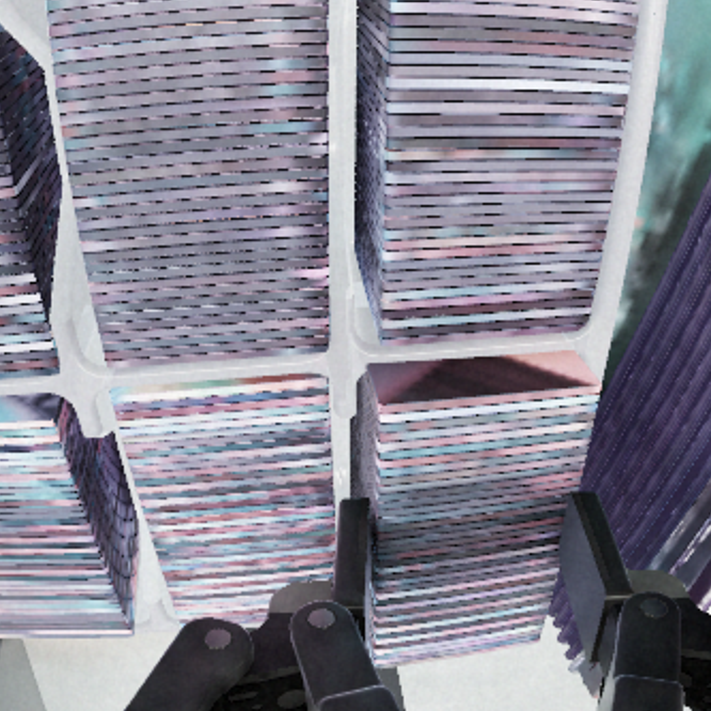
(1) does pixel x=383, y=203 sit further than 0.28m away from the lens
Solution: No.
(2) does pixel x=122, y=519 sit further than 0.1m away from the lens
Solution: Yes.
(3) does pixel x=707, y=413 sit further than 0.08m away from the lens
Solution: Yes.
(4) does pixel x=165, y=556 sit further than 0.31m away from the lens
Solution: No.
